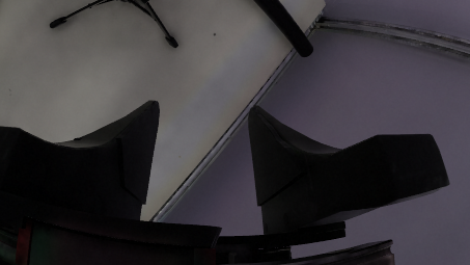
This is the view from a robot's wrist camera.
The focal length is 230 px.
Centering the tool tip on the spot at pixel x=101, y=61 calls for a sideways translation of 14.8 centimetres left.
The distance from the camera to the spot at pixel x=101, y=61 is 29.1 centimetres.
